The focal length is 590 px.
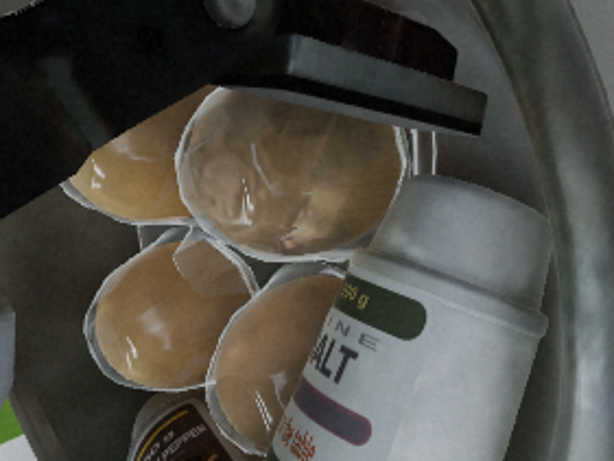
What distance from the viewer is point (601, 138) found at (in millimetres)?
64

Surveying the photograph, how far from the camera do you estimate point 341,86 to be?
74 mm

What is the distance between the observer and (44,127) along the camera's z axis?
53 mm

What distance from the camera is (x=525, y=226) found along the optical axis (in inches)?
3.65

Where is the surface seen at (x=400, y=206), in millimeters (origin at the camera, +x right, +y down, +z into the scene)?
(18, -4, 102)

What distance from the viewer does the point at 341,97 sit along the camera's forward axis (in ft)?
0.243

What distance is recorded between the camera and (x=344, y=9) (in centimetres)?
7.6

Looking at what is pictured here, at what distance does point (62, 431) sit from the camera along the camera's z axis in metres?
0.194

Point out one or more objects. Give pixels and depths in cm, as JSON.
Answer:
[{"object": "white toy salt shaker", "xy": [451, 258], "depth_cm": 9.2}]

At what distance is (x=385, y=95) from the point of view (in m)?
0.077

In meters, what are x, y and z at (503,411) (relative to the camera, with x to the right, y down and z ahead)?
(0.033, 0.030, 0.091)
